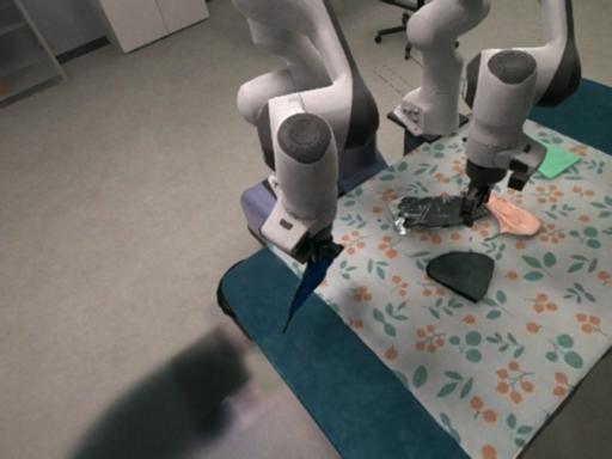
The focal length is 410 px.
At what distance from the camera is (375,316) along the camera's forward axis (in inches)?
36.70

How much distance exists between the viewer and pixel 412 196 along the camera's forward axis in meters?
1.156

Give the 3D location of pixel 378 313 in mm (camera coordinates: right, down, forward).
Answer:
(165, 192, 935)

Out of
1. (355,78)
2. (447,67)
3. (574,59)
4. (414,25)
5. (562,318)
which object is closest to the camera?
(355,78)

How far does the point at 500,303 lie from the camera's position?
0.912m

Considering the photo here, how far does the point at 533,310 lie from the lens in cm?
89.0

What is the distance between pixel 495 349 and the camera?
847 millimetres

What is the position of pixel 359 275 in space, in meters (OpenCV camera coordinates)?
(0.131, 0.113, 1.009)

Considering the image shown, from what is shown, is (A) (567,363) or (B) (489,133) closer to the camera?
(B) (489,133)

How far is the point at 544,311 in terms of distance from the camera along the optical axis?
34.86 inches

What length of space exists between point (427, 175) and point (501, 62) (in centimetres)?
57.8

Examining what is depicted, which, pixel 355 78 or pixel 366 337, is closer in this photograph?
pixel 355 78

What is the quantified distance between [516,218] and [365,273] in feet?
1.362

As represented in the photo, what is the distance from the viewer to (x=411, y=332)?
0.895 meters

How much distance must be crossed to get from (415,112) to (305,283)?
749mm

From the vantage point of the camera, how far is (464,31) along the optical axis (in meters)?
1.089

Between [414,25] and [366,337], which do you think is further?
[414,25]

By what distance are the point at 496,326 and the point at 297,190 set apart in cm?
59.2

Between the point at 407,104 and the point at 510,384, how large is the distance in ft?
2.924

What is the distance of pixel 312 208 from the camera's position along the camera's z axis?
593 mm

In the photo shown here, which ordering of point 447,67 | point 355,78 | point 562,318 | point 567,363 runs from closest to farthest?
point 355,78 → point 567,363 → point 562,318 → point 447,67

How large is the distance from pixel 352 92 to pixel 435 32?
1.928 feet

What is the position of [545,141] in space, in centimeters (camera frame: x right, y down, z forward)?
(71.6, -26.2, 122.7)
